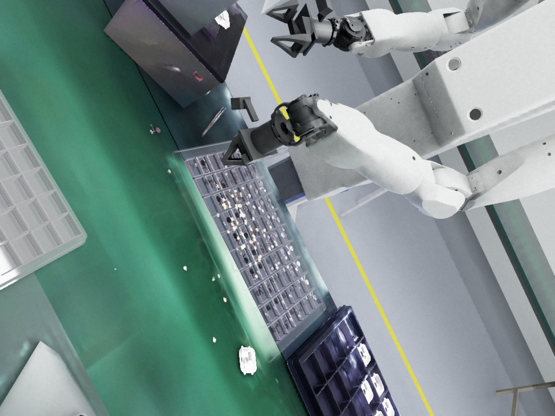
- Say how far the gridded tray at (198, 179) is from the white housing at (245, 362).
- Roughly 372 mm.
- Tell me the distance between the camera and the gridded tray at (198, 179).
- Roughly 1050 mm.
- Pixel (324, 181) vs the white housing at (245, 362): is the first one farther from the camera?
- Yes.
